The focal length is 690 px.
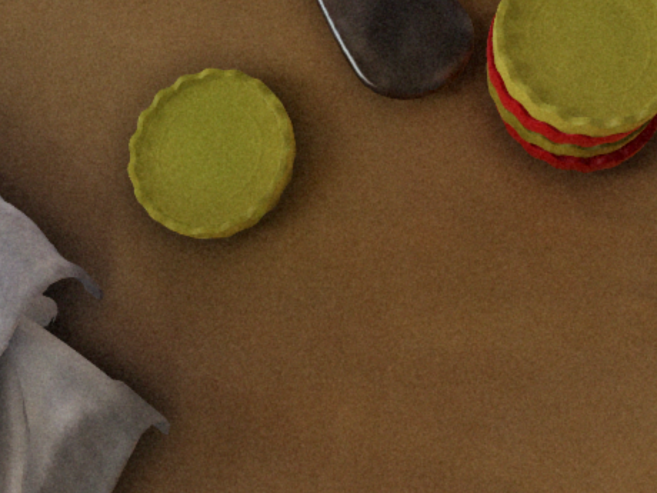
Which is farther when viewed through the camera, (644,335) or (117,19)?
(117,19)

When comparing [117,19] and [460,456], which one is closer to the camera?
[460,456]

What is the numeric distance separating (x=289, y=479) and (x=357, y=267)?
0.134ft

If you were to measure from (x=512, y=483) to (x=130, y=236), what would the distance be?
0.086 m

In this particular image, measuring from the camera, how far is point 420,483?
0.118m

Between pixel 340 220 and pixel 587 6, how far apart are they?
0.190ft

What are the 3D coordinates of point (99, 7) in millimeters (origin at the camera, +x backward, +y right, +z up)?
(-142, -52, 53)

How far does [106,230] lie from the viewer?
5.28 inches

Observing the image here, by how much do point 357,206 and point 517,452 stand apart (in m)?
0.053

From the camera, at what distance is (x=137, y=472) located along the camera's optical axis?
12.6 cm

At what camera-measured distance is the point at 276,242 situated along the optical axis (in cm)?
12.8

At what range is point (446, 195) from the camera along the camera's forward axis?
0.407ft

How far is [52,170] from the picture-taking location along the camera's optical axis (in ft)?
0.453

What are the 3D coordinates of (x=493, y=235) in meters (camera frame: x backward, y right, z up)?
(-0.122, 0.030, 0.002)

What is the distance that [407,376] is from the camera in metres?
0.121

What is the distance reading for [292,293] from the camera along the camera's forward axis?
4.97 inches
